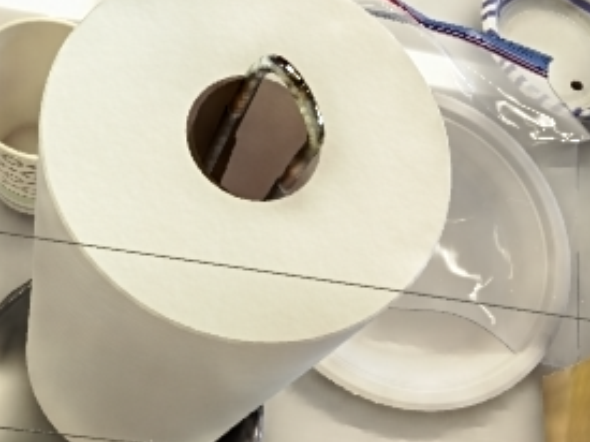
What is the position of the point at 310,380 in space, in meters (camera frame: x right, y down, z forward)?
(0.009, 0.102, 0.630)

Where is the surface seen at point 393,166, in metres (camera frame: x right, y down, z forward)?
(0.032, -0.018, 0.318)

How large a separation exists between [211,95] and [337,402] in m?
0.357

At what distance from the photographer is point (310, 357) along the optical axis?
0.317 m

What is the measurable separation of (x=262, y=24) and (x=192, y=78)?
0.033 metres

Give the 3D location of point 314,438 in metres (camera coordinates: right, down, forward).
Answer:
(0.011, 0.136, 0.617)

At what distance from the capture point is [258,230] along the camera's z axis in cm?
29.7

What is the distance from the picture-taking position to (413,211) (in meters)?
0.314

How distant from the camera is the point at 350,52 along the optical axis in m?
0.330

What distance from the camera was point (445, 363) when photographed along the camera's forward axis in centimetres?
65.6

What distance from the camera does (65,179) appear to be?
28.6cm

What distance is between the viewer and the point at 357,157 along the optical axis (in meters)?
0.316

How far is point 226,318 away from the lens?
0.284 m

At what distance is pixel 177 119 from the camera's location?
303mm
